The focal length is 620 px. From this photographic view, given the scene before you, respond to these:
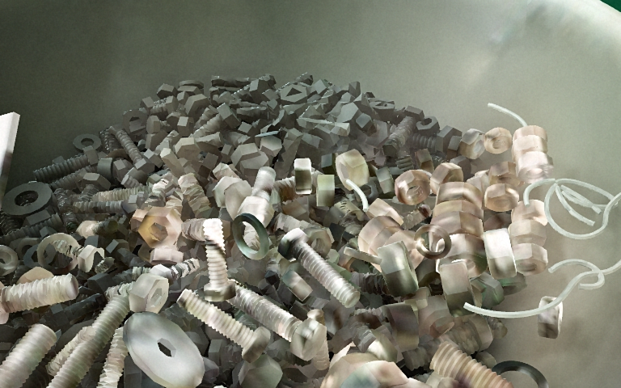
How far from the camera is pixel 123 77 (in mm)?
343

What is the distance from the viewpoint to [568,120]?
26.3cm

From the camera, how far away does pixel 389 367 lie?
0.517 ft

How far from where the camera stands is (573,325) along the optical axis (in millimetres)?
217

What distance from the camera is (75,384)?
20.5cm

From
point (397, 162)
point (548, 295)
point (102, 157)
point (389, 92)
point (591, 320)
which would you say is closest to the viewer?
point (591, 320)

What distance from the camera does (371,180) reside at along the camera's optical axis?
288 millimetres

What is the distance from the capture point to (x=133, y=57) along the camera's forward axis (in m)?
0.34

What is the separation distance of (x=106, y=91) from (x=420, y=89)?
17.2cm

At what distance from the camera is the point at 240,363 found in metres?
0.21

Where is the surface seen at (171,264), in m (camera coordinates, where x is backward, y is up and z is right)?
(-0.264, -0.030, -0.060)

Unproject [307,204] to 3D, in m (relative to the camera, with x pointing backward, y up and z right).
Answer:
(-0.286, -0.005, -0.001)

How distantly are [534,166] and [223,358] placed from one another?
0.13 metres

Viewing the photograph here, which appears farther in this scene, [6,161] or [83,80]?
[83,80]

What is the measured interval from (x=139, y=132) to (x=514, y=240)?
19.4cm

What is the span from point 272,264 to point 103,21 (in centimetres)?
18.1

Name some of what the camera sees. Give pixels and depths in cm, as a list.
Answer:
- threaded hardware (22,297): 21.4 cm

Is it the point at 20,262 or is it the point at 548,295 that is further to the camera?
the point at 20,262
